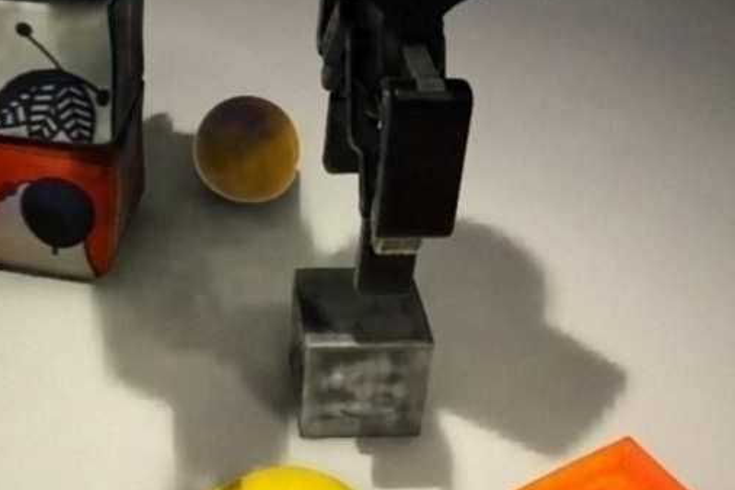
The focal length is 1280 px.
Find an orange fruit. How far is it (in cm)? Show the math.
Position in the image: (260, 150)
Edges: (193, 149), (298, 149)
Span in the image = 298 − 193 = 105 px
Actual span ≈ 5.9 cm
Distance = focal length × actual span ÷ span in the image = 1280 × 5.9 ÷ 105 = 71.9 cm
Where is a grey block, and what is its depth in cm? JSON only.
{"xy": [347, 351], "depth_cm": 54.0}
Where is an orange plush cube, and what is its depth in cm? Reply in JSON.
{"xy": [42, 202], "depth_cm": 61.6}
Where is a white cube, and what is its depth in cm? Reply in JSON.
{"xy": [87, 74], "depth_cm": 57.7}
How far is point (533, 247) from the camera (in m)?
0.695
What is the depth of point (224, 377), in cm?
59.7
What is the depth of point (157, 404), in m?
0.579
